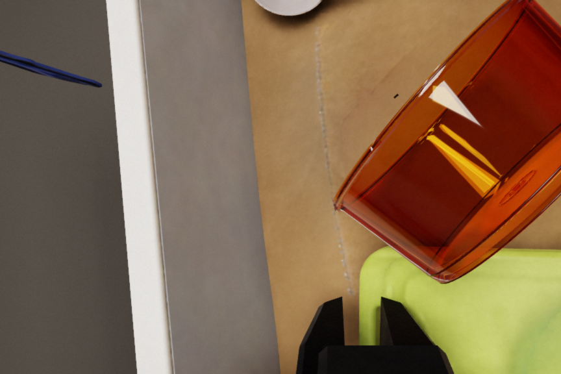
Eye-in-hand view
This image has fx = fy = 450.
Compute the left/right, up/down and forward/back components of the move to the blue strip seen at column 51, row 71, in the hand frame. Left by 5.8 inches, up by 3.8 inches, forward by 2.6 inches.
